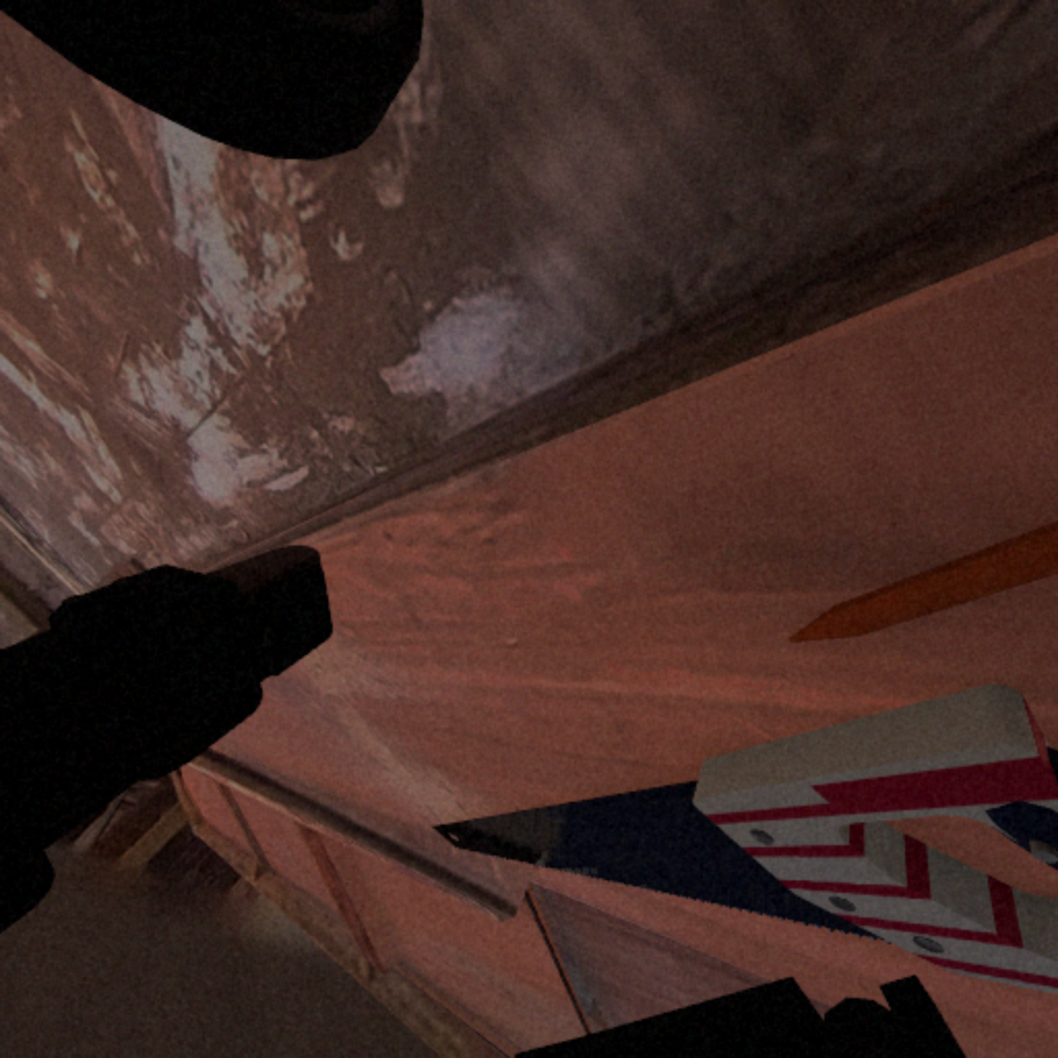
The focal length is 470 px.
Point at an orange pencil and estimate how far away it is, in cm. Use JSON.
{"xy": [835, 623], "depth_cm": 13.6}
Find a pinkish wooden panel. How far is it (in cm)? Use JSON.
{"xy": [432, 926], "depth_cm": 70.9}
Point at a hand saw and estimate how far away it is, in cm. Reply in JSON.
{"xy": [771, 825], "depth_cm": 18.5}
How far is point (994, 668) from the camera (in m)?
0.128
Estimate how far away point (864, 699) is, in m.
0.154
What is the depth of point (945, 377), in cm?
9.9
